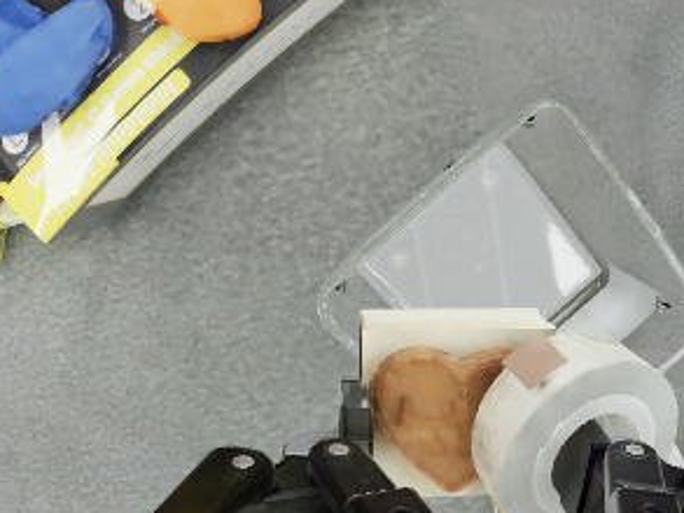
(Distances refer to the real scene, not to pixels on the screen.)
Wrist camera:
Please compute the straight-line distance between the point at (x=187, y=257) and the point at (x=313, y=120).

~3.2 inches

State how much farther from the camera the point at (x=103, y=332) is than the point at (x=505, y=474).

Something like 5.5 inches.

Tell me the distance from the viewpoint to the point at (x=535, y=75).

Around 9.8 inches.

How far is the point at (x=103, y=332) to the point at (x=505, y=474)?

Roughly 8.1 inches.

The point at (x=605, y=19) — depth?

Somewhere near 9.6 inches.

